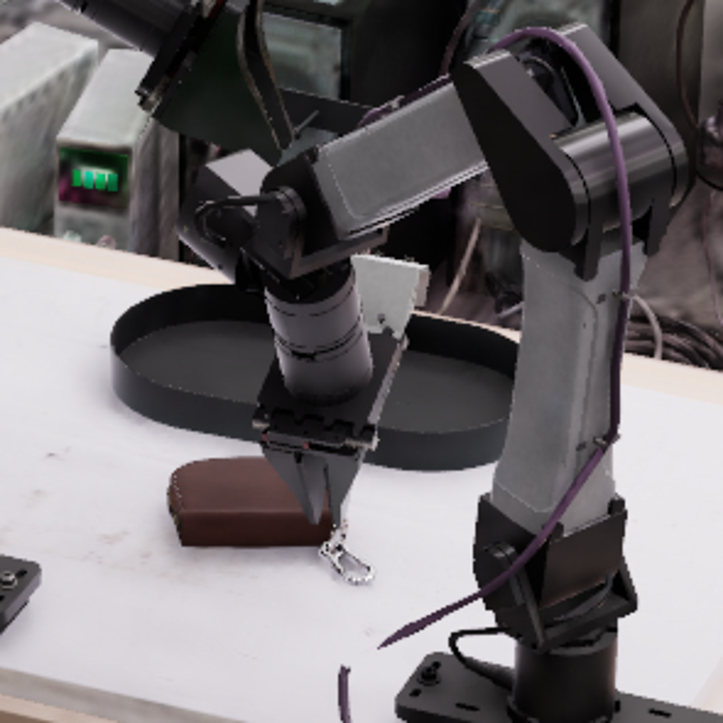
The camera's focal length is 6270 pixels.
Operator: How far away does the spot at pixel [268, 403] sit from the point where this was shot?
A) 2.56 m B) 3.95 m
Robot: B
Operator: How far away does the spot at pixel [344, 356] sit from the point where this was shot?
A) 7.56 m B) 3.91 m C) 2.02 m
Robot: B
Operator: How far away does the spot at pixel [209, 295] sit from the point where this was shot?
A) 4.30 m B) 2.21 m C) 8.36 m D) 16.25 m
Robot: A
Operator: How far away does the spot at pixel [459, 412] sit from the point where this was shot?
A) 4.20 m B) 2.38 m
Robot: A
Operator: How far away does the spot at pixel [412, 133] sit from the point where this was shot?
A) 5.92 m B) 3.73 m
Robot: B
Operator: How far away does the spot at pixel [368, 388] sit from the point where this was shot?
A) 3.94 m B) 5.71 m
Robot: A
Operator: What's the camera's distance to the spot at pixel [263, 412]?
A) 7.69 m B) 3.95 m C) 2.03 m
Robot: B
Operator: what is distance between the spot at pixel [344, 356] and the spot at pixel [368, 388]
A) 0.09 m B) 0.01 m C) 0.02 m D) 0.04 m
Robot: D
